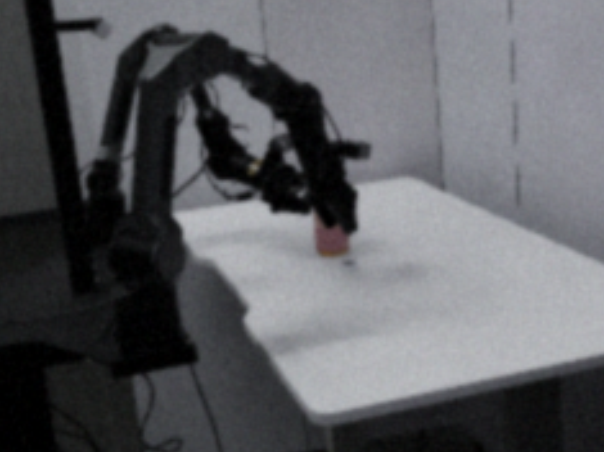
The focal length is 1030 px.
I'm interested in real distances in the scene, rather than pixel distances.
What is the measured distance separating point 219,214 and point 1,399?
827 mm

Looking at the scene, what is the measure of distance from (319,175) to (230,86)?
80.9 centimetres

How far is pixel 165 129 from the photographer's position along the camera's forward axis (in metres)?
1.39

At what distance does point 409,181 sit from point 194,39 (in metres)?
1.15

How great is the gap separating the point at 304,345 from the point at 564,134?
748 mm

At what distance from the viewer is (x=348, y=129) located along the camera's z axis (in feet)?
8.02

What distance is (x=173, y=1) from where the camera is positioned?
90.52 inches

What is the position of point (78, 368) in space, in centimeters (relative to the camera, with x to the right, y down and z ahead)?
(-75.6, 48.3, 352.1)

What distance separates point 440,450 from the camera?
2.67 meters

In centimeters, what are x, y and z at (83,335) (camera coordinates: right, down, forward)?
(-31.5, 15.8, 150.1)

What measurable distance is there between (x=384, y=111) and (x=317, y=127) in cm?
85.1

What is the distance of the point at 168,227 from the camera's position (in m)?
1.37

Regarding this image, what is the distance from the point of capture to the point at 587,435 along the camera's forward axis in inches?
79.28

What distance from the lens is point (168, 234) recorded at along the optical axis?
137.1 cm

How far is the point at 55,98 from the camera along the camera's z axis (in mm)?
1624

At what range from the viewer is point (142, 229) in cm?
138.2

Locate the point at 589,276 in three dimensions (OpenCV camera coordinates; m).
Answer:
(0.462, 0.080, 1.636)

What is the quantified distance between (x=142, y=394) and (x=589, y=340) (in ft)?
4.52
